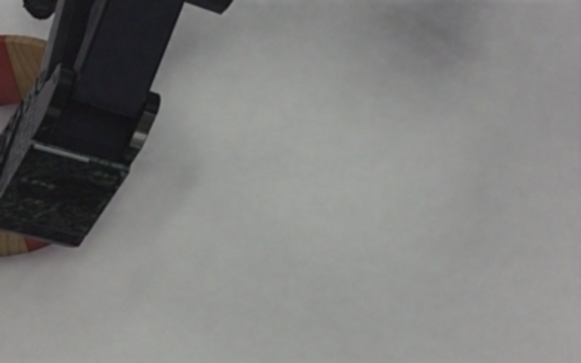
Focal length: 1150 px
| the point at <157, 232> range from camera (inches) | 16.0 |
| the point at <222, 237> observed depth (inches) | 16.0 |
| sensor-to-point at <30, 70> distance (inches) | 16.9 |
